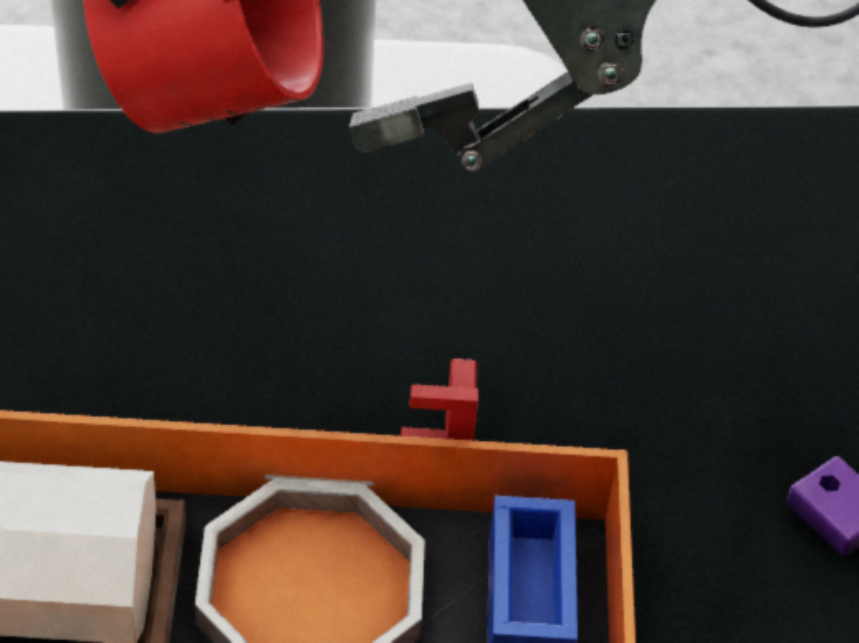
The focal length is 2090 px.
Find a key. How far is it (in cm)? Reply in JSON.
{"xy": [838, 521], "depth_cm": 64.4}
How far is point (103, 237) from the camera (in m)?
0.730
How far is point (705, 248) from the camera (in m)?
0.737
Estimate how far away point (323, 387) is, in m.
0.686
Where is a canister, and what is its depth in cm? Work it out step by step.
Position in the image: (32, 519)
Endpoints: (1, 636), (12, 462)
Apparent size = √((12 - 1)² + (636 - 462)²) = 174 px
True size ≈ 4.8 cm
Depth = focal length × true size / apparent size = 2090 × 4.8 / 174 = 57.7 cm
